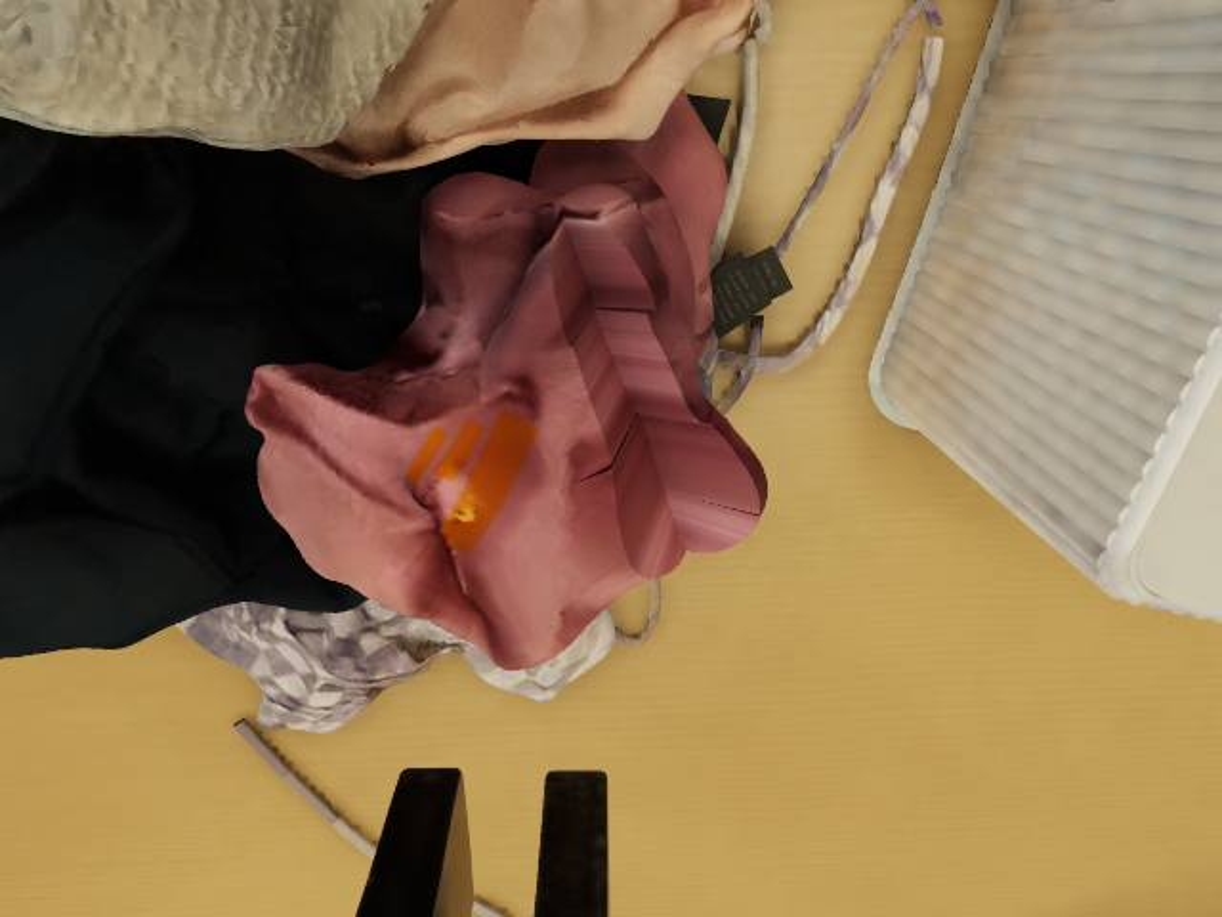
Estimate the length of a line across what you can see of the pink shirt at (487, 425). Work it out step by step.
Real span: about 16.0 cm
Opposite edges: (296, 544), (712, 287)
Span in the image = sqrt((712 - 296)^2 + (544 - 287)^2) = 489 px
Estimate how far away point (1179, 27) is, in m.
0.216
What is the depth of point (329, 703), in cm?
38.4
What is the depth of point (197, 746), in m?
0.420
